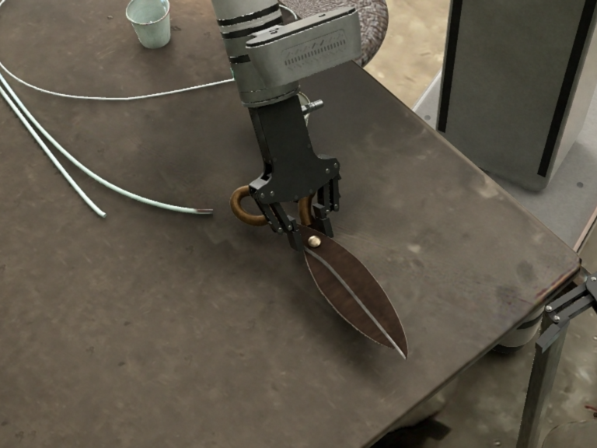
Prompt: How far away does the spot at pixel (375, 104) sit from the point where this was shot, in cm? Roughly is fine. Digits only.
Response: 105

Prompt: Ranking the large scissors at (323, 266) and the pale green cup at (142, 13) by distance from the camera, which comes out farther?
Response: pale green cup

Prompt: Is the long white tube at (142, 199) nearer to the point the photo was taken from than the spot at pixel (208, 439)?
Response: No.

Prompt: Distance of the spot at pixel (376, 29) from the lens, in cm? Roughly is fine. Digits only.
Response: 154

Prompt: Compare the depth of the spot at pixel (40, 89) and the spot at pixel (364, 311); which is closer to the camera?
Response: spot at pixel (364, 311)

